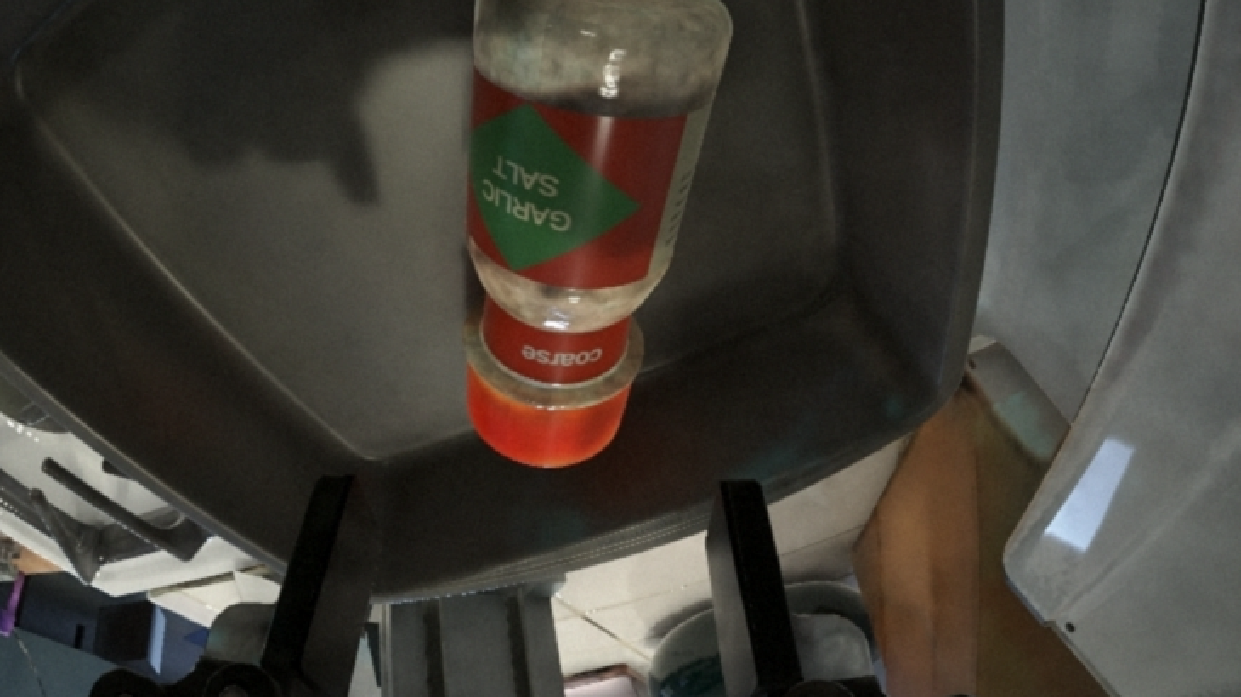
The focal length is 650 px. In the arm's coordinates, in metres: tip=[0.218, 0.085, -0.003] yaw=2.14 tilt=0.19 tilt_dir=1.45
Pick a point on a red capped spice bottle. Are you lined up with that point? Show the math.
Red capped spice bottle: pixel (634, 89)
Where the gripper would land: (522, 347)
Offset right in the picture ≈ 0.021 m
Offset up in the picture ≈ 0.063 m
Picture right, in the arm's axes = (cos(yaw), sin(yaw)) = (cos(2.14), sin(2.14)) = (-0.539, 0.842)
Picture up, in the arm's axes = (-sin(yaw), cos(yaw)) = (-0.842, -0.539)
Move = offset right * picture right + offset up * picture up = 0.021 * (-0.539, 0.842) + 0.063 * (-0.842, -0.539) = (-0.064, -0.016) m
New position = tip + move = (0.218, 0.085) + (-0.064, -0.016) = (0.154, 0.069) m
Length of the move = sqrt((-0.064)^2 + (-0.016)^2) = 0.066 m
Lined up (within 0.02 m)? 0.066 >= 0.02, so no
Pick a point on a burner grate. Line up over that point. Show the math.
Burner grate: pixel (186, 534)
Where the gripper would land: (522, 347)
Offset right in the picture ≈ -0.184 m
Offset up in the picture ≈ -0.166 m
Picture right, in the arm's axes = (cos(yaw), sin(yaw)) = (cos(2.14), sin(2.14)) = (-0.539, 0.842)
Picture up, in the arm's axes = (-sin(yaw), cos(yaw)) = (-0.842, -0.539)
Move = offset right * picture right + offset up * picture up = -0.184 * (-0.539, 0.842) + (-0.166) * (-0.842, -0.539) = (0.239, -0.065) m
New position = tip + move = (0.218, 0.085) + (0.239, -0.065) = (0.457, 0.020) m
Length of the move = sqrt(0.239^2 + (-0.065)^2) = 0.248 m
Lined up already (within 0.02 m)? 0.248 >= 0.02, so no
